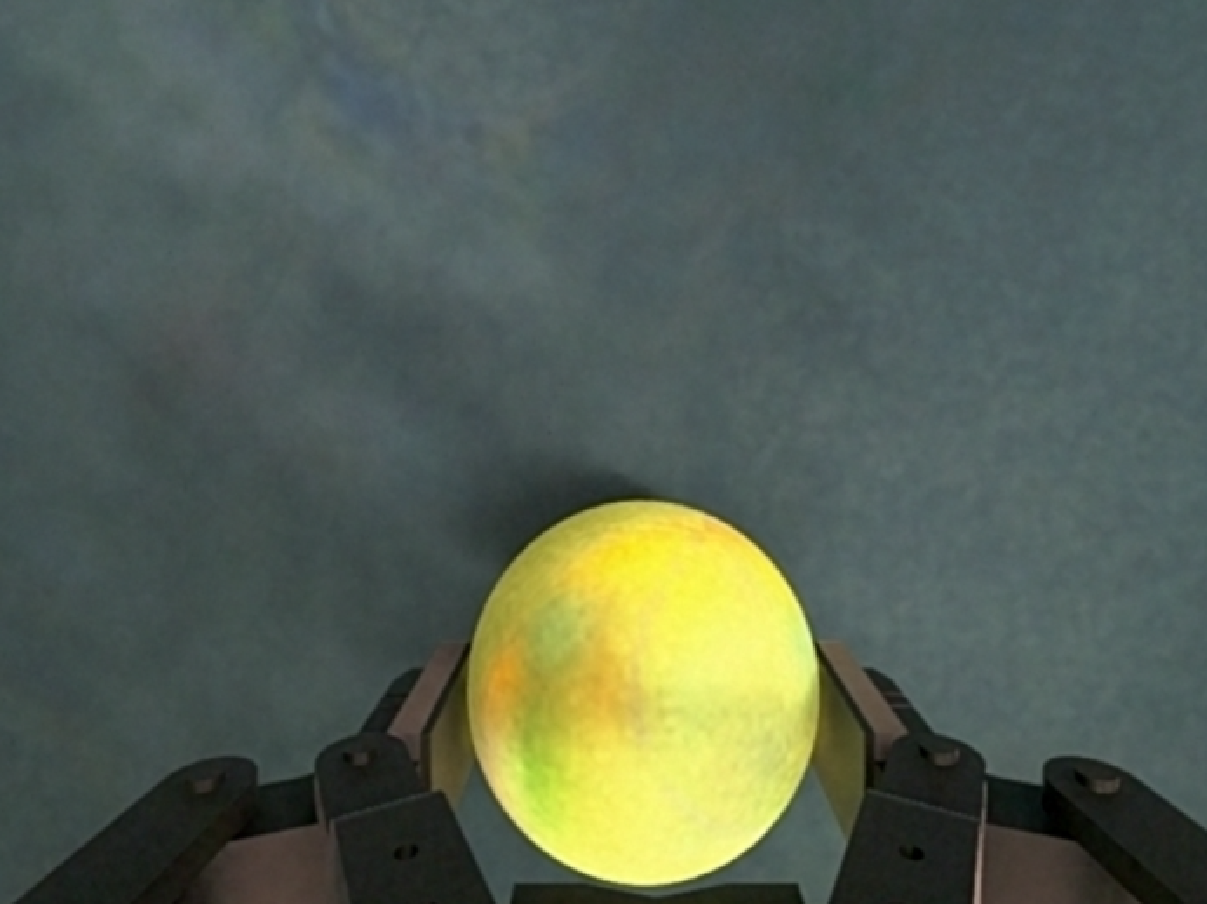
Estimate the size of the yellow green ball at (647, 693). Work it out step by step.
True size ≈ 5.9 cm
Edges: (466, 693), (818, 693)
Size in pixels = 818 − 466 = 352 px
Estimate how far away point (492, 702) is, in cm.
12.2
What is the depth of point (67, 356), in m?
0.17
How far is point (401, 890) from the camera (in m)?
0.07
